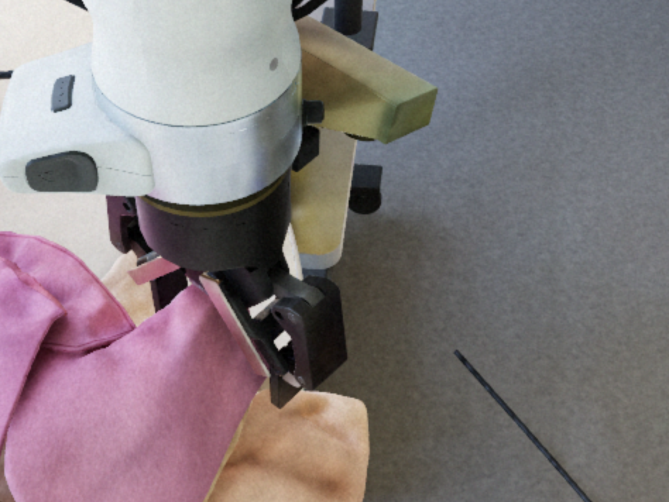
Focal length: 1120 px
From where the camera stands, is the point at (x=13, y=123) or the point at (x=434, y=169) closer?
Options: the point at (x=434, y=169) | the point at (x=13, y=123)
the point at (x=13, y=123)
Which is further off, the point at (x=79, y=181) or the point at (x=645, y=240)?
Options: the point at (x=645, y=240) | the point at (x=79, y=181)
the point at (x=645, y=240)
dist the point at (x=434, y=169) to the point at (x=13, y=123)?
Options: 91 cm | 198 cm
198 cm
